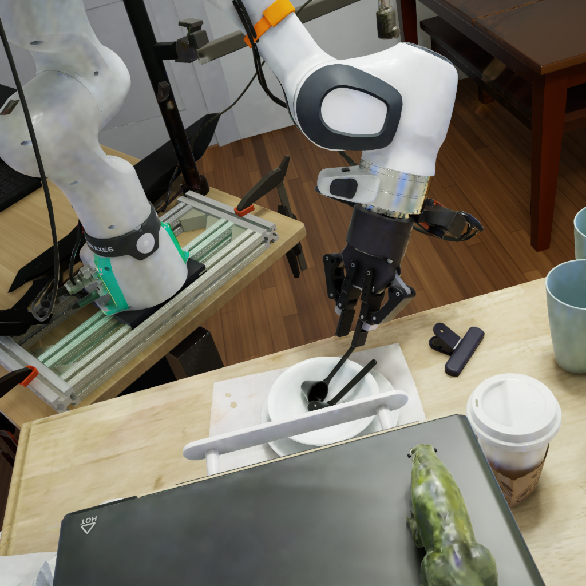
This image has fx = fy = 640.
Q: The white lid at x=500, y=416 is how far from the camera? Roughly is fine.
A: About 25 inches.
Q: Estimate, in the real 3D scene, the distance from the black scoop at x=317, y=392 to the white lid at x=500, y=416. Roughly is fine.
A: About 10 inches.
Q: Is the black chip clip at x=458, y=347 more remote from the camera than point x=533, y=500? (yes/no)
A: Yes.
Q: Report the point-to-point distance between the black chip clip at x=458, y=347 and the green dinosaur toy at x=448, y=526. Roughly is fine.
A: About 18 inches.
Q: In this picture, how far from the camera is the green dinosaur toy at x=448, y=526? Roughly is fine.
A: About 16 inches.
